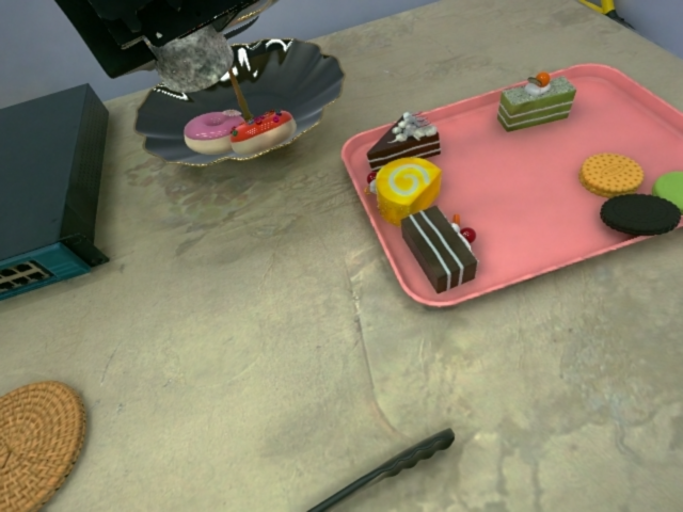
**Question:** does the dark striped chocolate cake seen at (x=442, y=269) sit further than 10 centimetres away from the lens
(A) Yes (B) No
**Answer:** (A)

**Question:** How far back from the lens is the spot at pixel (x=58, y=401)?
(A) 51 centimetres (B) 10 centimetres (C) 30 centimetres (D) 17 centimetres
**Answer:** (C)

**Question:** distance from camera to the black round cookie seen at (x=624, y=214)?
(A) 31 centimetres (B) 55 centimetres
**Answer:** (A)

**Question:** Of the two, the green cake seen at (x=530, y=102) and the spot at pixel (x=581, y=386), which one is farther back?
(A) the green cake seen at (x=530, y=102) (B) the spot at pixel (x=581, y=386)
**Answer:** (A)

